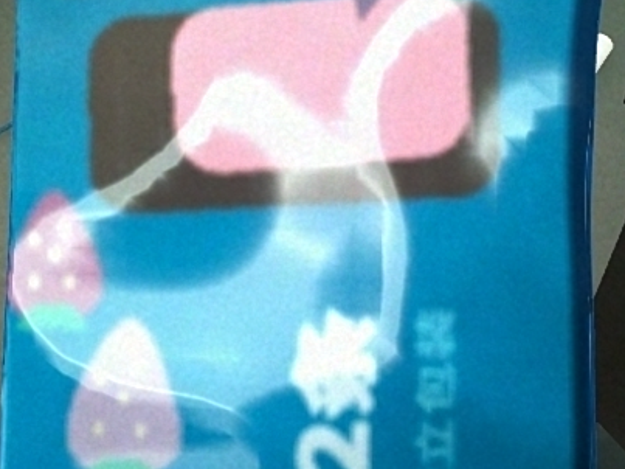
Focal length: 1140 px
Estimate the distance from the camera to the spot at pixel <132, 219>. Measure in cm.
9.9
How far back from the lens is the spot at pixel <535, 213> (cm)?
9.5
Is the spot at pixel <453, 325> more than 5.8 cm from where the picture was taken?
Yes
